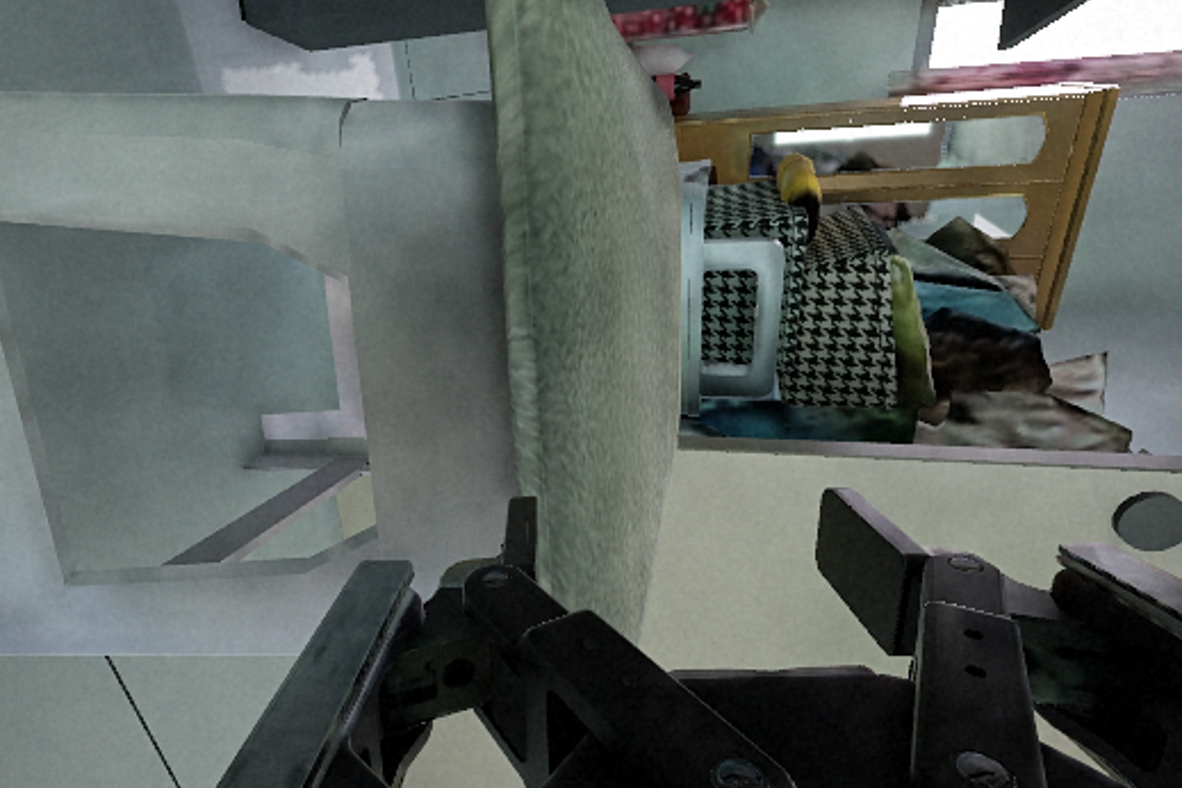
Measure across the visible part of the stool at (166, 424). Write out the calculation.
Physical span: about 27.4 cm
Opposite edges: (166, 93), (166, 655)
Apparent span = 655 - 93 = 562 px
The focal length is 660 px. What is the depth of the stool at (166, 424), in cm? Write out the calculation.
Depth = focal length * physical span / apparent span = 660 * 27.4 / 562 = 32.2 cm
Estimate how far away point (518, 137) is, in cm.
20.8
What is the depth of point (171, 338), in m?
0.60
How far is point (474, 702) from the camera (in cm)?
11.5
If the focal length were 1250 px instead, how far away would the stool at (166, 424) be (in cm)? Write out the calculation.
Depth = focal length * physical span / apparent span = 1250 * 27.4 / 562 = 60.9 cm
